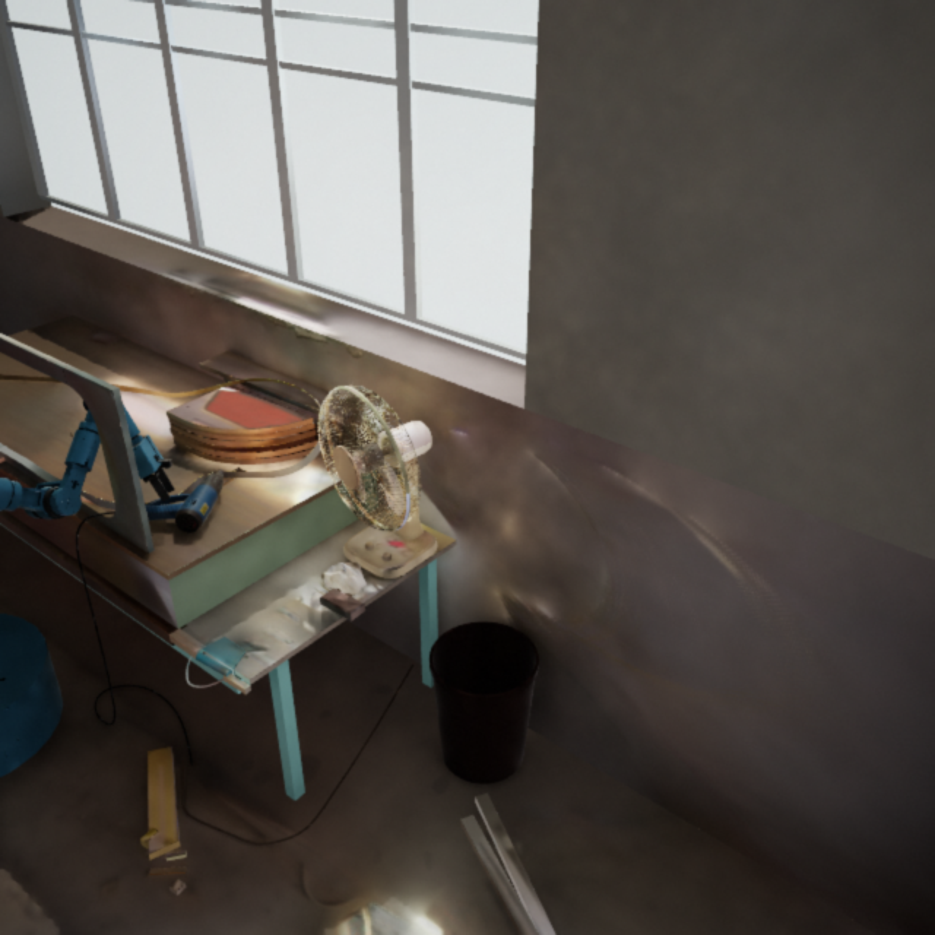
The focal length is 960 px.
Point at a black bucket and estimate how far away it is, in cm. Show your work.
Position in the image: (493, 719)
Edge pixels: (484, 622), (484, 784)
Size in pixels = 784 - 622 = 162 px
Physical size: about 48.3 cm
Depth = focal length * physical size / size in pixels = 960 * 48.3 / 162 = 286.2 cm
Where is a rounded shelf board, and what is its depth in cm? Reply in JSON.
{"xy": [228, 418], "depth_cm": 293.6}
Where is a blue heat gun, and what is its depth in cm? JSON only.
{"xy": [199, 501], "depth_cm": 262.5}
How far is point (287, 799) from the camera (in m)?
2.842
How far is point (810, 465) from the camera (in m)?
2.057
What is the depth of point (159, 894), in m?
2.573
